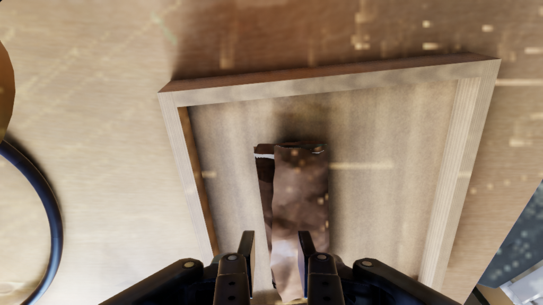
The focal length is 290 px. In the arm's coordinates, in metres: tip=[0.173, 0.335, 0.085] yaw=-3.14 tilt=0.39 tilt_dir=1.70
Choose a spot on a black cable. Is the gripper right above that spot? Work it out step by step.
Black cable: at (31, 173)
Spot straight below the gripper: (275, 238)
Gap right in the picture ~ -0.149 m
Gap up in the picture ~ 0.037 m
Picture right, in the arm's axes = (cos(yaw), sin(yaw)) = (cos(-3.14), sin(-3.14)) = (-1.000, -0.002)
Picture up, in the arm's axes = (-sin(yaw), cos(yaw)) = (0.002, -1.000)
Move = gap right * picture right + gap up * picture up = -0.149 * (-1.000, -0.002) + 0.037 * (0.002, -1.000) = (0.149, -0.037) m
Goal = tip + move = (0.173, 0.335) + (0.149, -0.037) = (0.322, 0.298) m
Distance to move = sqrt(0.149**2 + (-0.037)**2) = 0.154 m
Lined up (within 0.02 m)? 0.154 >= 0.02, so no
